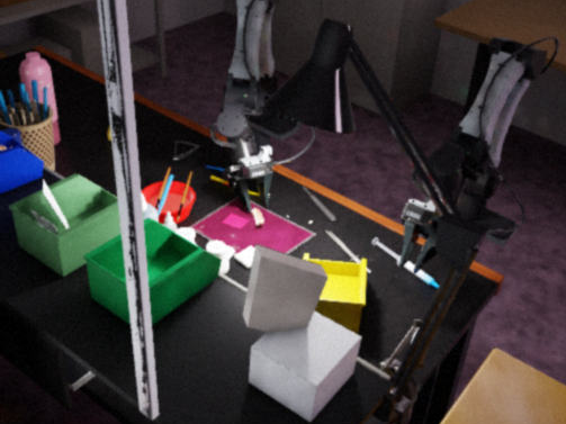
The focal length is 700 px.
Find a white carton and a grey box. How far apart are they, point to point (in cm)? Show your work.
White carton: at (301, 380), depth ~ 86.1 cm
Grey box: at (293, 299), depth ~ 87.1 cm
Offset in the image plane ~ 9.8 cm
Depth offset = 87.1 - 86.1 = 1.0 cm
Straight-line distance = sqrt(offset in the image plane**2 + depth offset**2) = sqrt(9.8**2 + 1.0**2) = 9.9 cm
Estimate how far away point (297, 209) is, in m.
1.547
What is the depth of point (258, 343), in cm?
89.6
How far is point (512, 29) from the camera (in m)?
2.736
